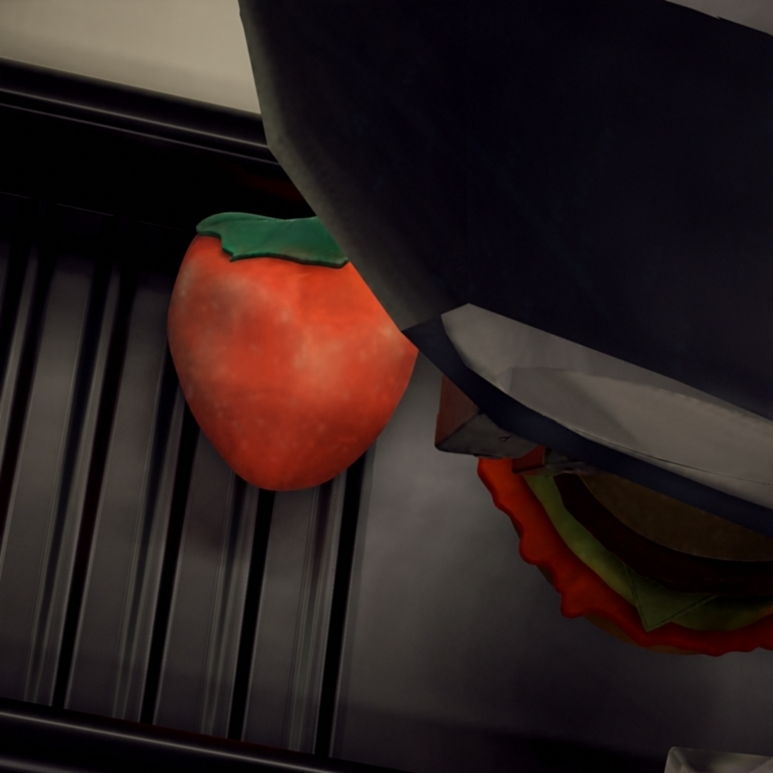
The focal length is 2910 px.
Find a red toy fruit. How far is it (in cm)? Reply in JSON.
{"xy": [267, 314], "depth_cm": 55.5}
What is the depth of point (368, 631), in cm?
58.2
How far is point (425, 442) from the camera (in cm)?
60.5
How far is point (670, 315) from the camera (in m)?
0.223
